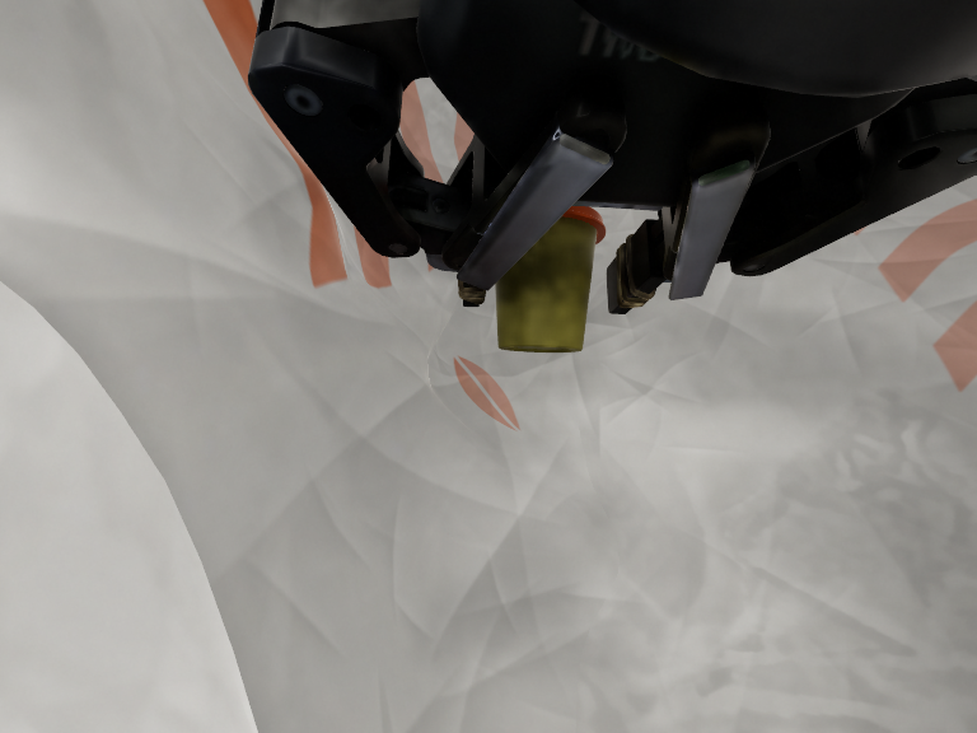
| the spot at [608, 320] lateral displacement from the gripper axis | 0.035 m right |
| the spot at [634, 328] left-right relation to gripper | right |
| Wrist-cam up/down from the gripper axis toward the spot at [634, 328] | down |
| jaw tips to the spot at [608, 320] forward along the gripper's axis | 0.017 m |
